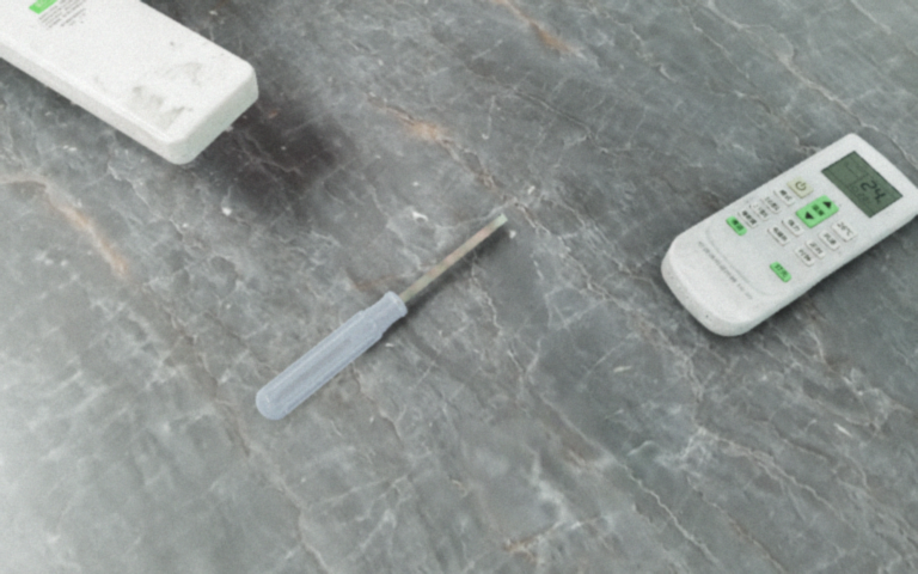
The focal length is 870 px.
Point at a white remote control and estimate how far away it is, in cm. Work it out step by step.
Position in the image: (74, 40)
Edge pixels: (90, 112), (154, 8)
Apparent span = sqrt((154 - 90)**2 + (112 - 8)**2) = 122 px
Actual span ~ 5.7 cm
Depth = focal length * actual span / apparent span = 870 * 5.7 / 122 = 40.6 cm
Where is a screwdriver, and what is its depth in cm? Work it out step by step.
Position in the image: (335, 352)
Edge pixels: (260, 412), (505, 216)
Apparent span = sqrt((505 - 260)**2 + (412 - 216)**2) = 314 px
Actual span ~ 14.9 cm
Depth = focal length * actual span / apparent span = 870 * 14.9 / 314 = 41.3 cm
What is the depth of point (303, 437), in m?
0.372
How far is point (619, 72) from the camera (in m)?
0.490
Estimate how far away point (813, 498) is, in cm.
37.1
